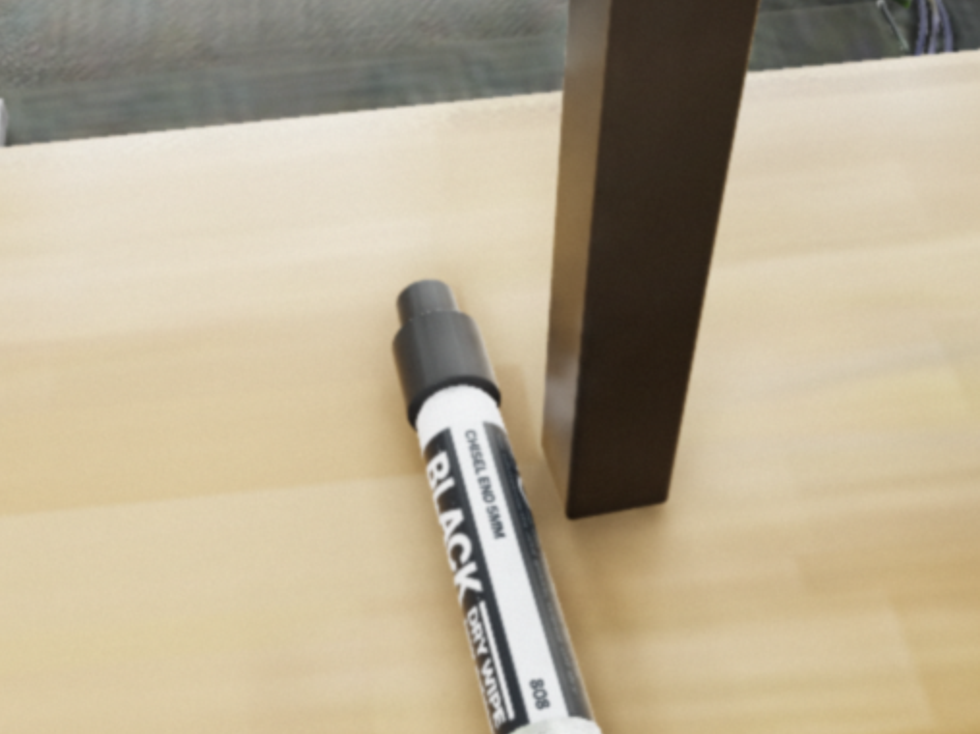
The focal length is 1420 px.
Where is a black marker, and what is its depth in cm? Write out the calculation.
Position in the image: (530, 680)
Edge pixels: (467, 636), (560, 607)
Size in pixels = √((560 − 467)² + (636 − 607)²) = 97 px
Real size ≈ 1.7 cm
Distance = focal length × real size ÷ size in pixels = 1420 × 1.7 ÷ 97 = 24.9 cm
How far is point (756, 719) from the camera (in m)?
0.25
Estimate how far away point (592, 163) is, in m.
0.21
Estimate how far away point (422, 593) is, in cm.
26.8
